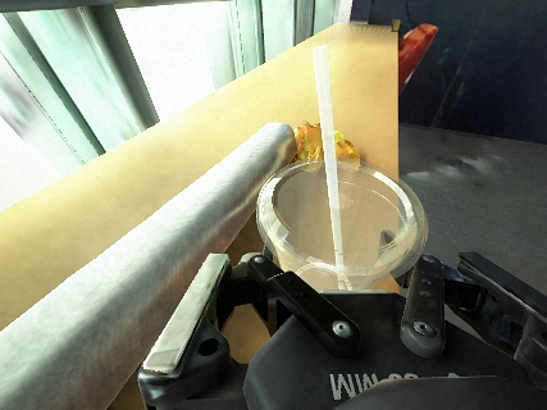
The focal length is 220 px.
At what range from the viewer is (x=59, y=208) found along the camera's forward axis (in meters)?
0.302

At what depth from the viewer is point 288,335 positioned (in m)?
0.074

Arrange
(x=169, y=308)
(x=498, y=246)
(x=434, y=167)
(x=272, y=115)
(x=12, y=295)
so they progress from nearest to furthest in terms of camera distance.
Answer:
(x=169, y=308), (x=12, y=295), (x=272, y=115), (x=498, y=246), (x=434, y=167)

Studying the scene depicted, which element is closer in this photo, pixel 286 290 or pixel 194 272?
pixel 286 290

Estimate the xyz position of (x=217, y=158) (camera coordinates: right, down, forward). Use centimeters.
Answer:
(-8.8, -7.6, 37.2)

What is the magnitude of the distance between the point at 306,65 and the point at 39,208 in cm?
80.4

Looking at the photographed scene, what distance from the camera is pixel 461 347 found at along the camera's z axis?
0.214ft

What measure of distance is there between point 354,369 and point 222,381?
0.039 m

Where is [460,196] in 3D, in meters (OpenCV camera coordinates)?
(1.149, -0.052, 1.261)

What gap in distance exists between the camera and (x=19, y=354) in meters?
0.116

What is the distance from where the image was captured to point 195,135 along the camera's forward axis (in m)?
0.430

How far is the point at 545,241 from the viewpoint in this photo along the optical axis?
1.006m

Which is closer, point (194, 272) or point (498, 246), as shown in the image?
point (194, 272)

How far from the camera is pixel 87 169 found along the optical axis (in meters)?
0.360

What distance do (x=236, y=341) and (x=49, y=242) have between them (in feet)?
0.775

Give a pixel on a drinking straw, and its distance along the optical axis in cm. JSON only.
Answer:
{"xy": [333, 190], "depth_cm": 11.8}

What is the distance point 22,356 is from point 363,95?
2.220 feet

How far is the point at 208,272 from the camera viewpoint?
10.1cm
